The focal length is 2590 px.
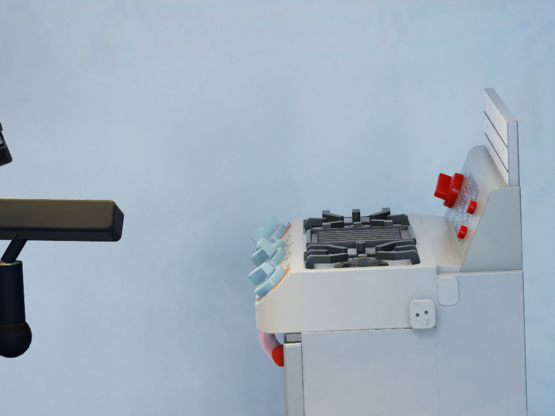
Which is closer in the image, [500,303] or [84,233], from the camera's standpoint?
[84,233]

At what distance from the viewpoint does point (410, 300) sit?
270.7 centimetres

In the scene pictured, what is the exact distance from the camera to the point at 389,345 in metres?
2.714

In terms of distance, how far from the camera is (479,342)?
2.714m

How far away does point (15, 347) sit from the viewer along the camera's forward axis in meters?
2.263

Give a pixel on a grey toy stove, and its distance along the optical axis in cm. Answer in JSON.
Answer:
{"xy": [420, 301], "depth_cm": 270.4}

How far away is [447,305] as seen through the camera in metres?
2.708

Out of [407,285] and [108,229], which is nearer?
[108,229]

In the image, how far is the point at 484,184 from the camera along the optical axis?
278.1cm

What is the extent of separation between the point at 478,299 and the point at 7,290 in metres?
0.634

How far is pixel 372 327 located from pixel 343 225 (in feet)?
0.944

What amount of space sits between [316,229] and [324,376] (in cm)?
26.4

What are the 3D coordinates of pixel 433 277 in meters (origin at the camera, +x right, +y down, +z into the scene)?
(0.163, 0.072, 2.703)

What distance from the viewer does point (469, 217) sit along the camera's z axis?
2803 mm

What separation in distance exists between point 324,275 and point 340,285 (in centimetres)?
2.0

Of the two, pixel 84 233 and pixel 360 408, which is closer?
pixel 84 233

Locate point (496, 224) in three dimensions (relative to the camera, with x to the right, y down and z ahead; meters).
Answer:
(0.229, 0.017, 2.704)

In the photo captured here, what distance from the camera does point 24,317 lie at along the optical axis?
227.3 cm
